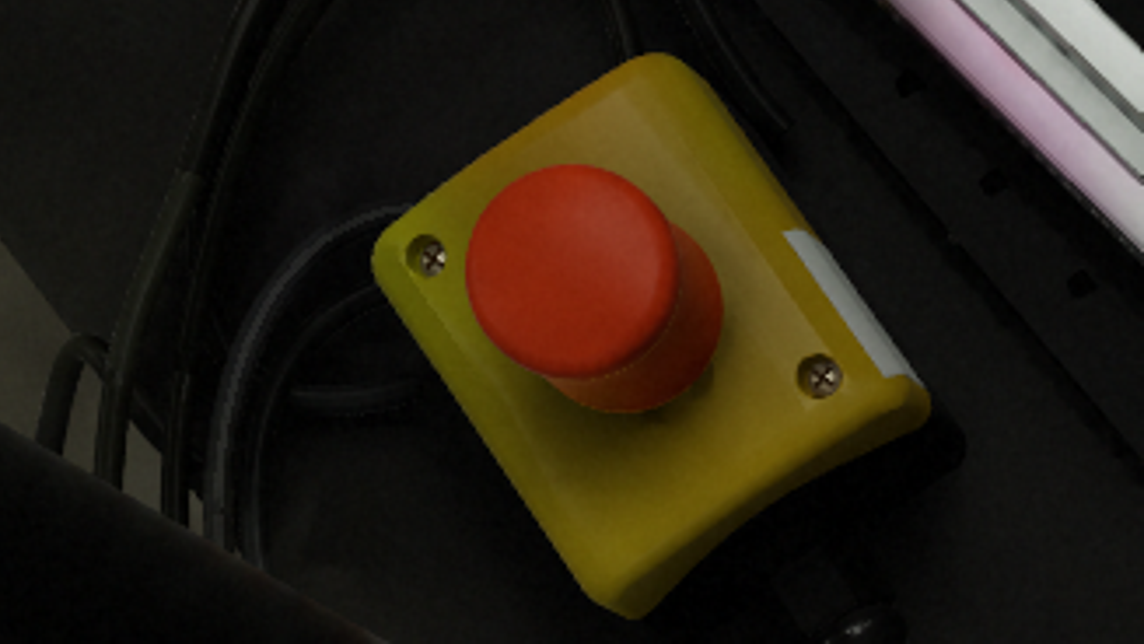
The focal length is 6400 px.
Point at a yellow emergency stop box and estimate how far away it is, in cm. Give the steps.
Position in the image: (540, 260)
Edges: (496, 196), (689, 388)
Size in pixels = √((689 - 496)² + (388 - 196)²) = 272 px
Physical size ≈ 5.0 cm
Distance from the camera = focal length × physical size / size in pixels = 6400 × 5.0 / 272 = 117.6 cm
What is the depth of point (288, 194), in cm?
122.6
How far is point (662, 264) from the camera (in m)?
1.091
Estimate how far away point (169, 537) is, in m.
0.609
